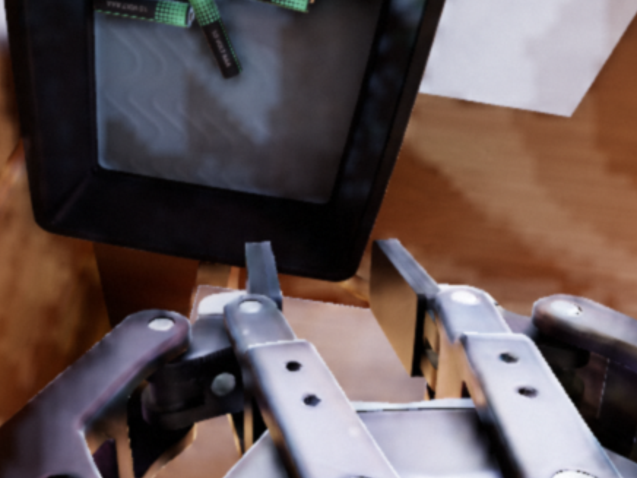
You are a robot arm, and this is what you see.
Q1. is point (590, 462) nearer to camera compared to point (333, 48)
Answer yes or no.
A1. Yes.

Q2. distance camera the battery at (227, 53)
(Unit: metres) A rough figure will do. Use a full sentence.
A2. The z-distance from the camera to the battery at (227, 53) is 0.28 meters.

Q3. Please determine how far apart point (287, 127) and the battery at (227, 53) are. (Unit: metres) A rough figure will do. Use a full sentence.
A3. The actual distance between point (287, 127) and the battery at (227, 53) is close to 0.05 meters.

